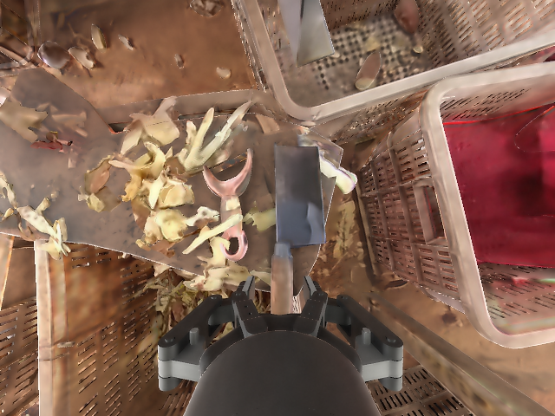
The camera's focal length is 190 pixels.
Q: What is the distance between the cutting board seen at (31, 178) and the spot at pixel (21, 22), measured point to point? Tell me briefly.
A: 669 millimetres
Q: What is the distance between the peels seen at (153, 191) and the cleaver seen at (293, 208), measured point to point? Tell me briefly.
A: 170 millimetres
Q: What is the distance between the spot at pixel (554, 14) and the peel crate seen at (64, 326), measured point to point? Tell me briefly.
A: 931 millimetres
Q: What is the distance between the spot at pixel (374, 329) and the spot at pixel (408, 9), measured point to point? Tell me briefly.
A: 793 millimetres
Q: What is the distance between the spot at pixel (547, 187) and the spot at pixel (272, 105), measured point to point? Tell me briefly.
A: 525 millimetres
